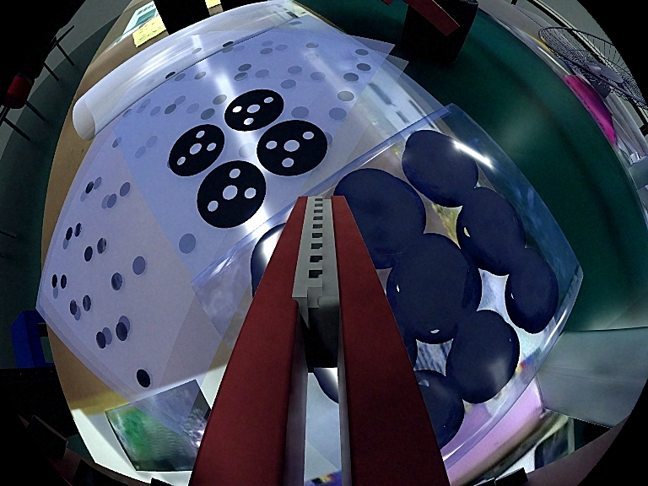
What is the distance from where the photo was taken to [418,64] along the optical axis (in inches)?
7.54

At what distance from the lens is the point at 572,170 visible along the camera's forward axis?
16.2 cm

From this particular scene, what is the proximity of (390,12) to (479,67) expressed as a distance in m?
0.160

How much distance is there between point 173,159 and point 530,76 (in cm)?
47.1

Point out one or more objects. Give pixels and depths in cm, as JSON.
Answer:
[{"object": "yellow sheet", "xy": [150, 32], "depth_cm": 23.8}, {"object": "black disc", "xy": [284, 139], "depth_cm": 14.9}, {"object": "translucent plastic roll", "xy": [175, 51], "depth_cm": 14.9}]

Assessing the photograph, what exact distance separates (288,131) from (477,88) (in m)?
0.214

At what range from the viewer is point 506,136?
0.552 feet

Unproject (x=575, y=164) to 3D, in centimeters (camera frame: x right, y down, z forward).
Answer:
(30.3, -9.5, 16.6)

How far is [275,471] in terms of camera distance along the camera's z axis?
0.042 feet

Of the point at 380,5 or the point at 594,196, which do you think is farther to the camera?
the point at 380,5

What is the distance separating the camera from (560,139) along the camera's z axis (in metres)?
0.174

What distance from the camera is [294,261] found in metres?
0.039

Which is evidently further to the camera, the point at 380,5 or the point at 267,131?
the point at 380,5

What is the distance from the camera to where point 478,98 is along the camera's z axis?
18.1 cm

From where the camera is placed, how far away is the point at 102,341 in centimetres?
11.4

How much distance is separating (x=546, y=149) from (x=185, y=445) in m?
0.410

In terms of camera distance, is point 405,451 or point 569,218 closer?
point 405,451

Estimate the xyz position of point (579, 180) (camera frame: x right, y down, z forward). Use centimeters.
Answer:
(29.5, -7.3, 16.0)
